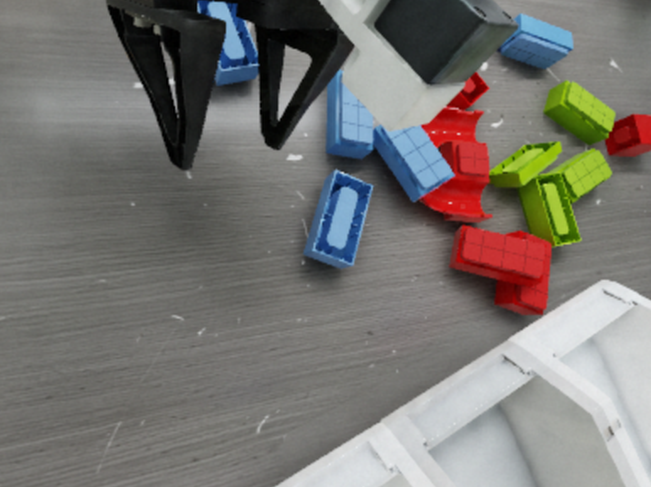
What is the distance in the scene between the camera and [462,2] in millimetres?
111

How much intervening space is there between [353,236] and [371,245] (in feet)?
0.093

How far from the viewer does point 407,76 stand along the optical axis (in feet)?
0.415

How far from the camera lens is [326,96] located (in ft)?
1.087

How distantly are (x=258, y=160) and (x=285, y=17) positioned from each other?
14.9cm

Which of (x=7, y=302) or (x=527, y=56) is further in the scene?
(x=527, y=56)

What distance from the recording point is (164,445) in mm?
243

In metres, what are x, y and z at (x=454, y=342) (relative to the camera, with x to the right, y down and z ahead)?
(0.101, 0.078, 0.338)

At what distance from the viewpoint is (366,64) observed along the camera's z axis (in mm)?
132

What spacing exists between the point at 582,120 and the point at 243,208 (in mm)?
349

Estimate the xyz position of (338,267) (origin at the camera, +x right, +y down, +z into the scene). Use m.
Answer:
(0.008, 0.017, 0.301)

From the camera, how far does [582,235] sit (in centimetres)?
41.6

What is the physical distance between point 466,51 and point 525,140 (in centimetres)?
33.2

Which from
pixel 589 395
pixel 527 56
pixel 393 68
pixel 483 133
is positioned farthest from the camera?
pixel 527 56

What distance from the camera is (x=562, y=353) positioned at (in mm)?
313

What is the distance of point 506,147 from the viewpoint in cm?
39.9

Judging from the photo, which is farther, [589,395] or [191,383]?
[589,395]
